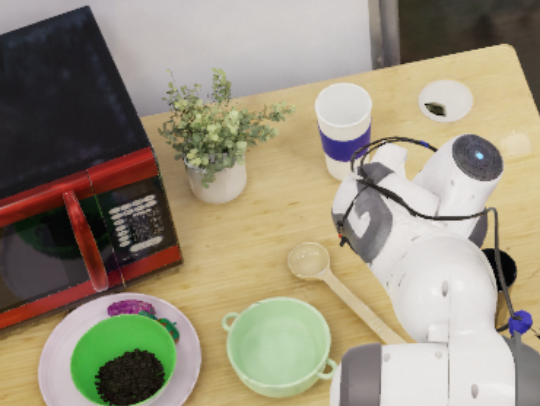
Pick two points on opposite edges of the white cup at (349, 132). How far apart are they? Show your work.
True span ≈ 7.9 cm
Edges: (319, 132), (370, 132)
Span in pixels = 370 - 319 = 51 px
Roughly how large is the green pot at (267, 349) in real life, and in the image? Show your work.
True span ≈ 15.4 cm
Edges: (230, 363), (329, 330)
Span in pixels = √((329 - 230)² + (363 - 330)²) = 104 px
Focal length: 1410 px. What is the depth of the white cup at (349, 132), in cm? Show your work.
Depth = focal length · true span / span in pixels = 1410 · 7.9 / 51 = 218.4 cm
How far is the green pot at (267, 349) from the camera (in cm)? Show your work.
Depth = focal length · true span / span in pixels = 1410 · 15.4 / 104 = 208.8 cm
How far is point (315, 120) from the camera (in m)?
2.391
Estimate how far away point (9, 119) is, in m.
2.063
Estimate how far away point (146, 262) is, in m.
2.168
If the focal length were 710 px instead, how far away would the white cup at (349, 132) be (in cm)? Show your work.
Depth = focal length · true span / span in pixels = 710 · 7.9 / 51 = 110.0 cm
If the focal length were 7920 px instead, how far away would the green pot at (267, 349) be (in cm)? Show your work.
Depth = focal length · true span / span in pixels = 7920 · 15.4 / 104 = 1172.8 cm
